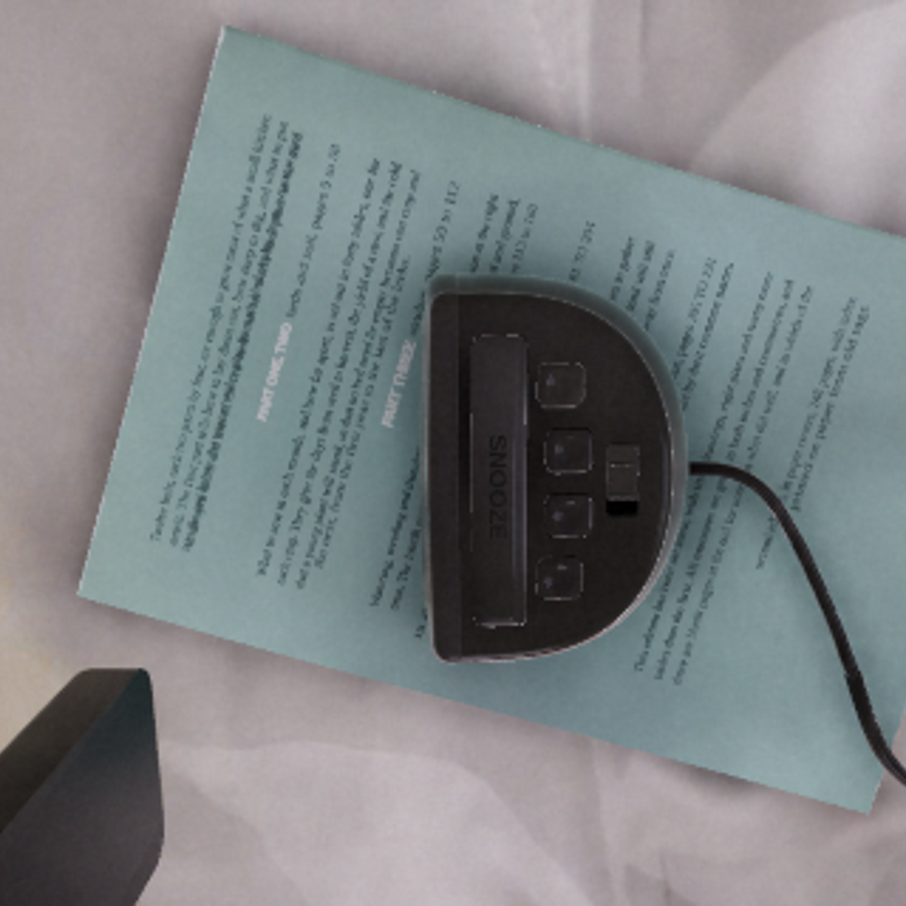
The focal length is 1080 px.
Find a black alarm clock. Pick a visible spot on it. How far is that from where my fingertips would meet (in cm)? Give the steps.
Where the fingertips would meet: at (572, 698), depth ≈ 12.4 cm
Black alarm clock: at (533, 564), depth ≈ 25.8 cm
Forward = object depth − fingertip depth = 25.8 − 12.4 = 13.4 cm
Right of the fingertips ≈ -0.2 cm
Down from the fingertips ≈ -0.1 cm
Total distance = √(forward² + right² + down²) = √(13.4² + (-0.2)² + (-0.1)²) = 13.4 cm
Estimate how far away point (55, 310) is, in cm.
31.2
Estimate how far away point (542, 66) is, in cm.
29.9
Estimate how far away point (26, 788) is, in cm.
8.3
